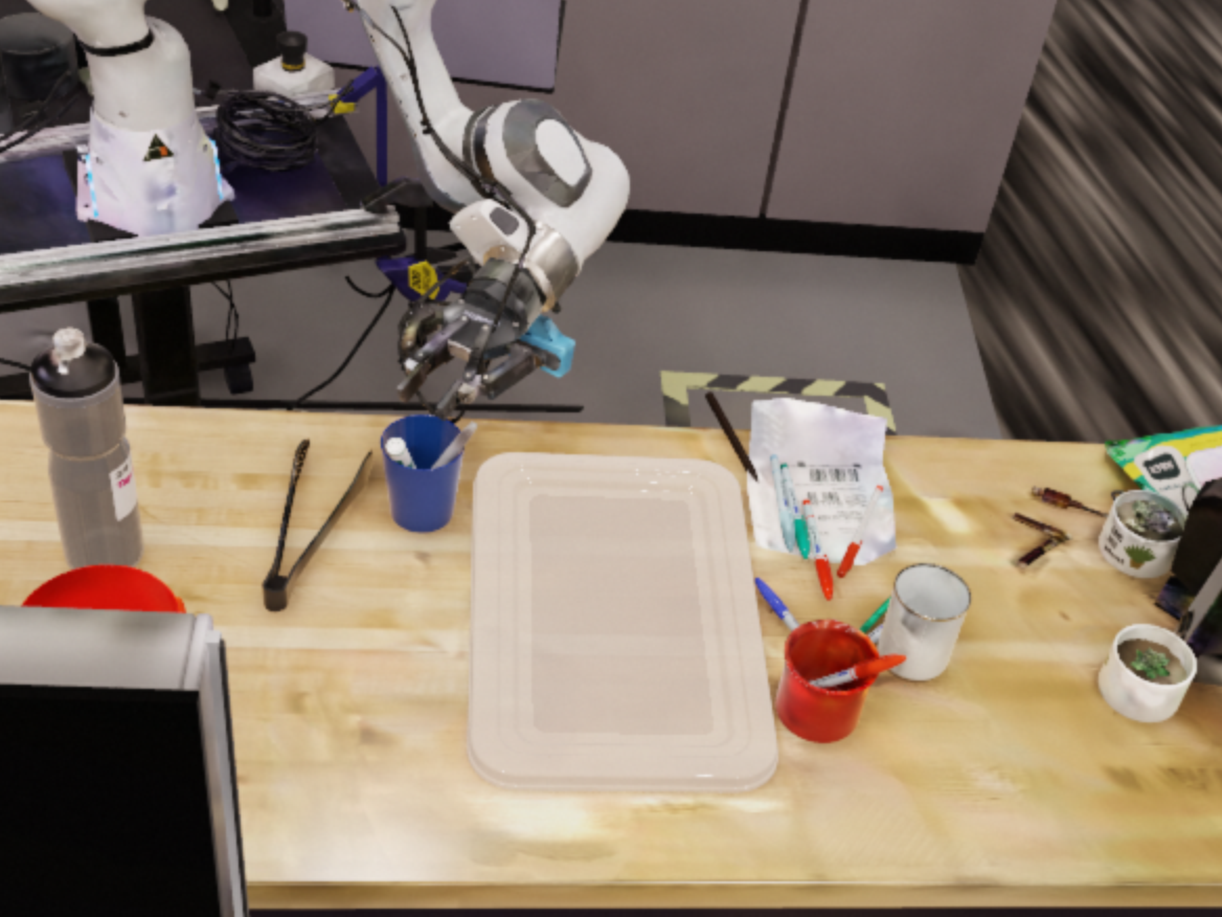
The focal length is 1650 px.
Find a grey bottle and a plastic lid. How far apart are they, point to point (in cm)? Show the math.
Grey bottle: at (82, 442), depth ≈ 142.4 cm
Plastic lid: at (599, 652), depth ≈ 155.1 cm
Gap across the image ≈ 47.9 cm
Depth gap = 155.1 - 142.4 = 12.7 cm
Total distance = sqrt(gap across the image^2 + depth gap^2) = sqrt(47.9^2 + 12.7^2) = 49.6 cm
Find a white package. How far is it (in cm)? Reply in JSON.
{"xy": [846, 446], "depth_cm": 180.3}
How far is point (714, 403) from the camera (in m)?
1.835
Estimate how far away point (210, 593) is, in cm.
155.5
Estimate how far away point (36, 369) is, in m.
1.394
